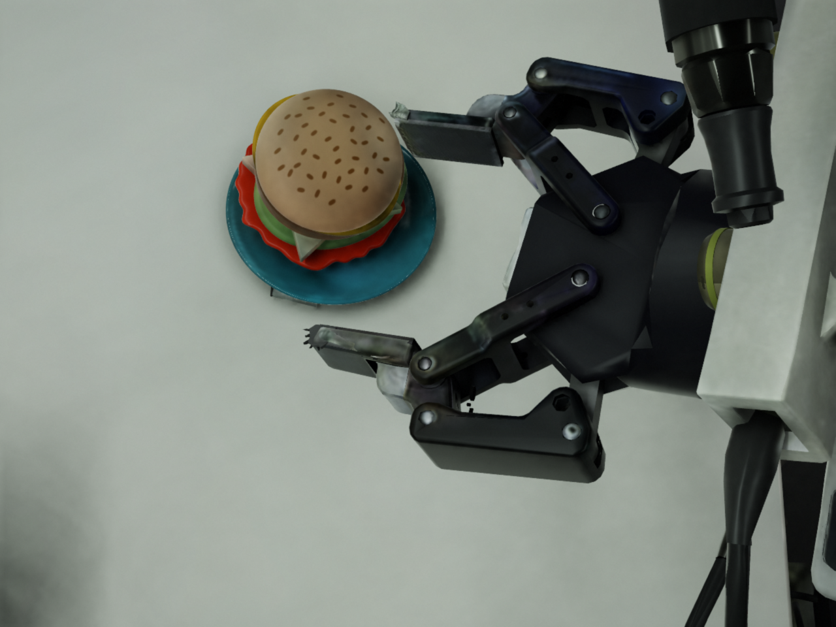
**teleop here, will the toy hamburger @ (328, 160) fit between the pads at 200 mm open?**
yes

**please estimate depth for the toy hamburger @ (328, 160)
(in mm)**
roughly 513 mm

